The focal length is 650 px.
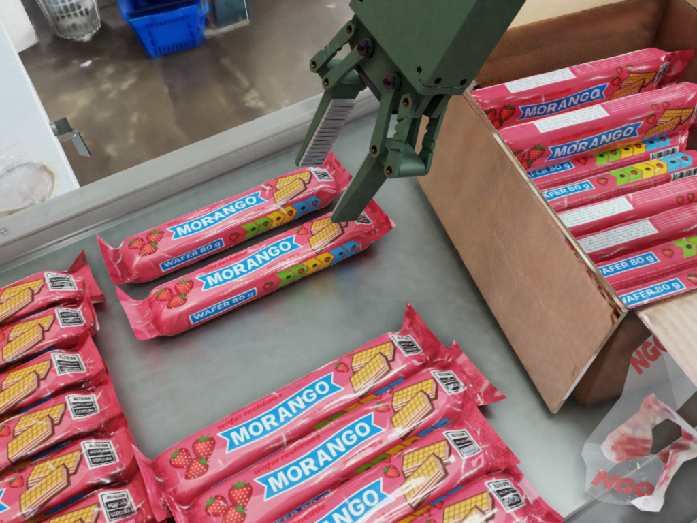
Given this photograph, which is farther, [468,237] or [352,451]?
[468,237]

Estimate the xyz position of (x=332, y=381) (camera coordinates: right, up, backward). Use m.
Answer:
(-0.012, -0.087, -0.474)

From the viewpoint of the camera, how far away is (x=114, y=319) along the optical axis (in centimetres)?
55.5

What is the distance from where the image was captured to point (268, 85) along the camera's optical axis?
2306mm

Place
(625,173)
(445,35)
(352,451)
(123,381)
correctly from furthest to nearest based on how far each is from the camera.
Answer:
1. (625,173)
2. (123,381)
3. (352,451)
4. (445,35)

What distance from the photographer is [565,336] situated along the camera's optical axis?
44.2 cm

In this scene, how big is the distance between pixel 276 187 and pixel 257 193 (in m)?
0.02

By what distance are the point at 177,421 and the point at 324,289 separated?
162 mm

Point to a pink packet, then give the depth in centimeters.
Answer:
(530,143), 54.7 centimeters

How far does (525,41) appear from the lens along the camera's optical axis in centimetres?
59.7

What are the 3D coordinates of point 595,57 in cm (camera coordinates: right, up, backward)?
(24.2, 20.0, -63.9)

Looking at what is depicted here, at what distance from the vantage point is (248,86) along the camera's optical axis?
2.31 meters

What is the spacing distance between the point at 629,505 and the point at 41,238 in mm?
525

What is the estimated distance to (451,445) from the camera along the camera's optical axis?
439 mm

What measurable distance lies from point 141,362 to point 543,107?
0.42 metres

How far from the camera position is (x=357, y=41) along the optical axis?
1.460 ft

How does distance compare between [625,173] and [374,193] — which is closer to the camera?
[374,193]

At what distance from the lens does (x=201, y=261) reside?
0.59 metres
